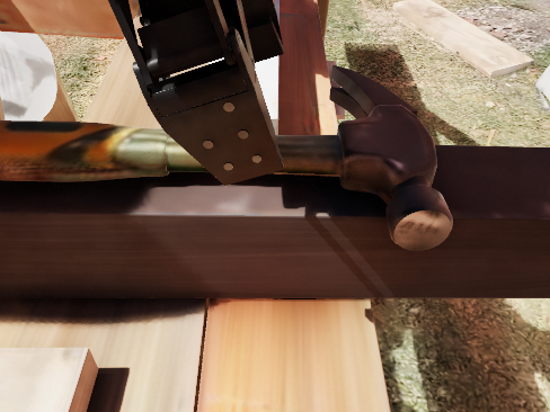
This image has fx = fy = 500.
How far does the pale board located at [494, 57] lie from the point of view of this shot? Give it in meters. Answer in a sentence. -> From the lens, the pale board located at [494, 57] is about 1.947 m away.
Give the depth of the spot at pixel [237, 365] relative to the camera. Give it in meters. Answer in a sentence. -> Judging by eye, the spot at pixel [237, 365] is 0.265 m from the camera.
Depth of the spot at pixel [547, 188] from the viewer? Give it in meters. Answer in a sentence. -> The z-distance from the camera to the spot at pixel [547, 188] is 0.266 m.
Give the 3D distance separating the spot at pixel [126, 257] and the pale board located at [494, 57]. Give it in meters. Answer in a sentence. -> Measured point to point, the spot at pixel [126, 257] and the pale board located at [494, 57] are 2.032 m apart.
Estimate the real-world distance between the spot at pixel [87, 296] and the spot at pixel [328, 368]. Give it in meters. Answer in a sentence. -> Going straight from the spot at pixel [87, 296] to the spot at pixel [328, 368] covers 0.143 m.
The spot at pixel [237, 365] is how far from the spot at pixel [331, 256]? Give it in meters. Answer in a sentence. -> Between the spot at pixel [331, 256] and the spot at pixel [237, 365], the distance is 0.077 m.
depth of the spot at pixel [463, 198]
Give it in meters. Answer in a sentence. -> The spot at pixel [463, 198] sits 0.259 m from the camera.
How far away from the viewer does the spot at pixel [126, 257] sit? Give it in meters. Answer in a sentence. -> The distance between the lens and the spot at pixel [126, 257] is 0.270 m.
